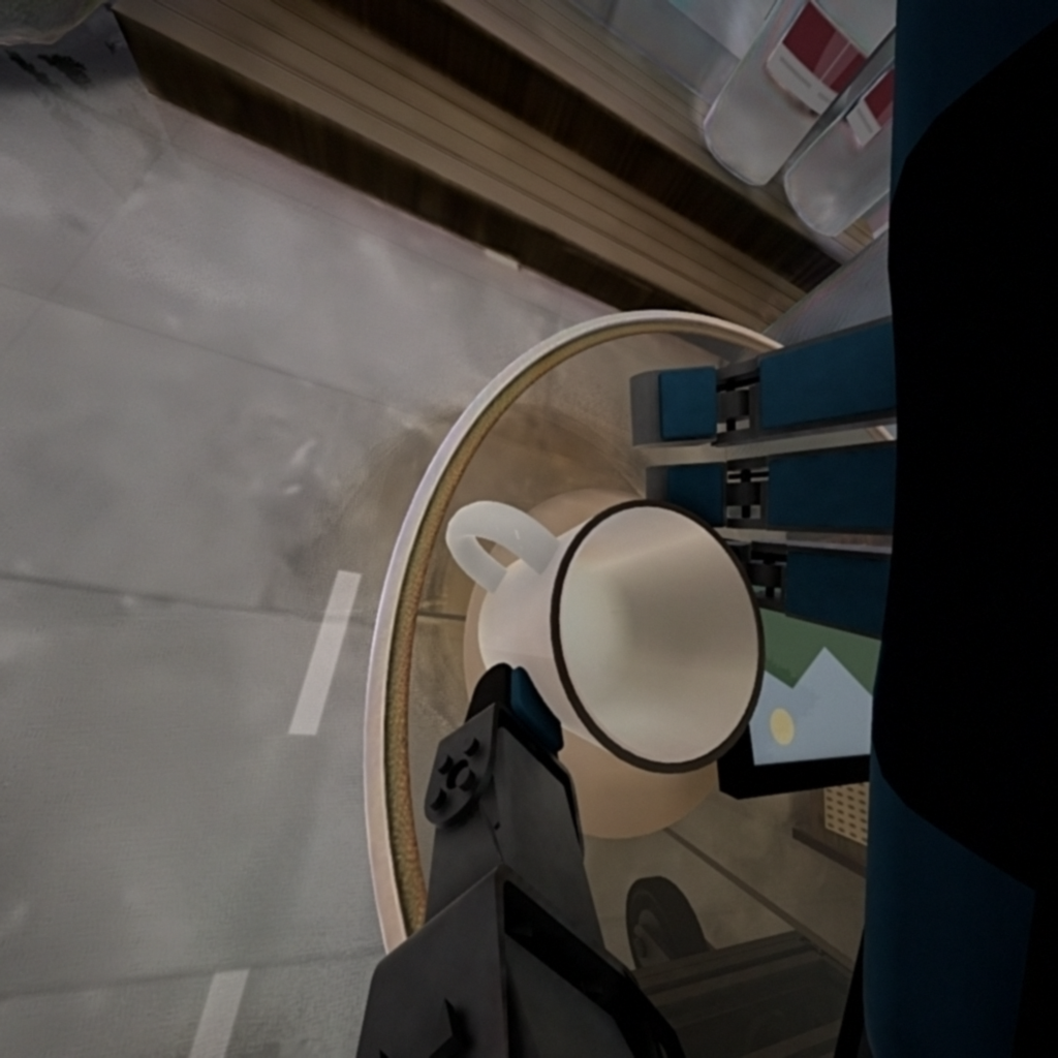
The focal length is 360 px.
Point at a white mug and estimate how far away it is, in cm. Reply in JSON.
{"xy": [625, 646], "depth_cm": 18.0}
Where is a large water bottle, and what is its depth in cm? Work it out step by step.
Pixel: (774, 111)
Endpoints: (754, 38), (831, 101)
Apparent size = √((831 − 754)² + (101 − 38)²) = 99 px
True size ≈ 24.1 cm
Distance from the camera = focal length × true size / apparent size = 360 × 24.1 / 99 = 87.6 cm
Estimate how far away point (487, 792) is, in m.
0.074
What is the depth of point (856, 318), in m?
0.734
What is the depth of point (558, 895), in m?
0.062
